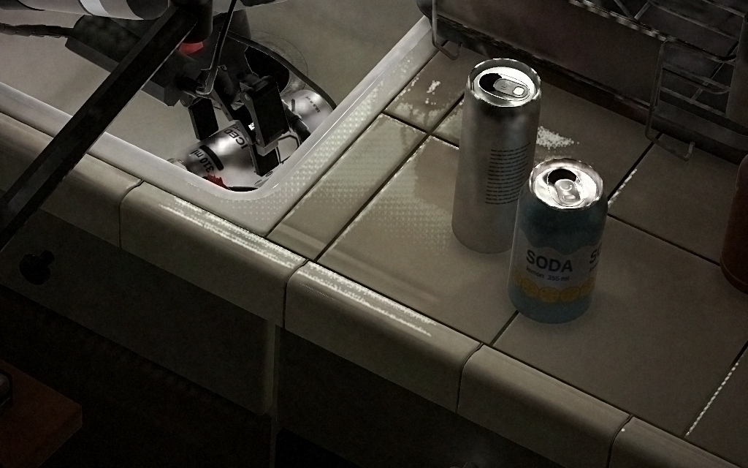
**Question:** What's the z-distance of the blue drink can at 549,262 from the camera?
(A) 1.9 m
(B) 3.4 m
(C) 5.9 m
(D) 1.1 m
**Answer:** (A) 1.9 m

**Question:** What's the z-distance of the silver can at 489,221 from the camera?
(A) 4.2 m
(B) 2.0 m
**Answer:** (B) 2.0 m

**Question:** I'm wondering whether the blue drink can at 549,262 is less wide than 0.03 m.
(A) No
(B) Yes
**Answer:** (A) No

